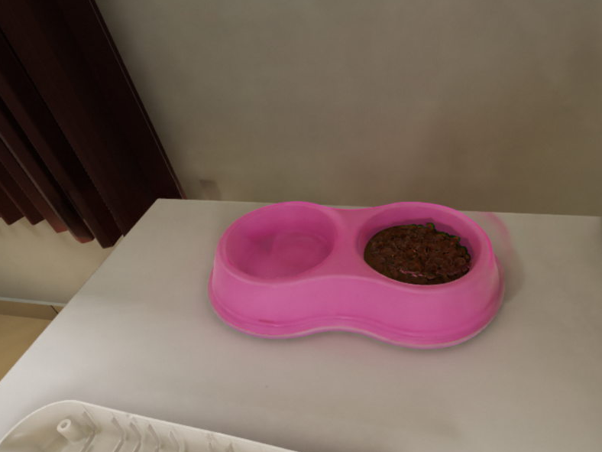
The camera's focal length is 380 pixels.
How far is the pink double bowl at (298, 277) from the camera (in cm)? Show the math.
Physical size ≈ 20.5 cm
Edges: (214, 261), (504, 281)
Size in the image = √((504 - 214)² + (281 - 261)²) = 291 px
Distance from the camera = focal length · physical size / size in the image = 380 · 20.5 / 291 = 26.8 cm
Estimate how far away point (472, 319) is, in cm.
24.6
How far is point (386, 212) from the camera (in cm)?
30.0
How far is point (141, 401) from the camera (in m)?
0.237
